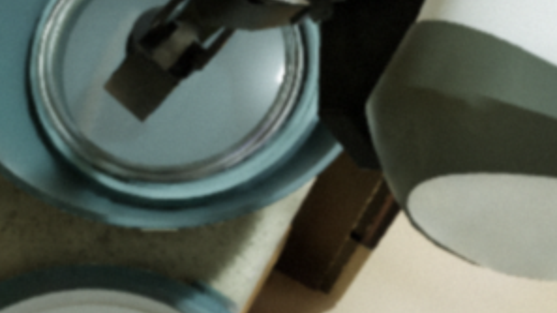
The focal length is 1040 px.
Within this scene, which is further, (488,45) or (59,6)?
(59,6)

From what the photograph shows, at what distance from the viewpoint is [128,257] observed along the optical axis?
73.5cm

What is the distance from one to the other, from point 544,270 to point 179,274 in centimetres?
44.4

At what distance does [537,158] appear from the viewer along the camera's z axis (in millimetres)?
284

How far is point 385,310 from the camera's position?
1634 mm

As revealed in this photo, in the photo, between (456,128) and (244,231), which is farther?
(244,231)

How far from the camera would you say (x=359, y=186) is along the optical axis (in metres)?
1.217

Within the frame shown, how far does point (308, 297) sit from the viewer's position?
1.628 metres

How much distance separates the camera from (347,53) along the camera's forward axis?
42.5cm

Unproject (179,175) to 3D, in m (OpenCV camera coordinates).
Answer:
(-0.068, 0.013, 0.706)

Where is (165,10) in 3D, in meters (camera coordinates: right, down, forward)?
(-0.055, -0.072, 0.506)

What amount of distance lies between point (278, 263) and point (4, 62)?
36.09 inches

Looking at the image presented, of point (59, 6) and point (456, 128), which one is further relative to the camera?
point (59, 6)

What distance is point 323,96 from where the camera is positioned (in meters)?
0.430

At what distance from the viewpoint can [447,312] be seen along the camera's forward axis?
64.70 inches

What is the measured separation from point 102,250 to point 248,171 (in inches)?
4.86

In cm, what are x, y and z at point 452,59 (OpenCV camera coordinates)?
(5.0, -2.8, 29.8)

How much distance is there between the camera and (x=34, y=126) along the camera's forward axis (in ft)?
2.407

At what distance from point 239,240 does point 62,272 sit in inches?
5.03

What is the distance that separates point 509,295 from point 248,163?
1.051m

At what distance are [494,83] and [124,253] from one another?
1.599 feet
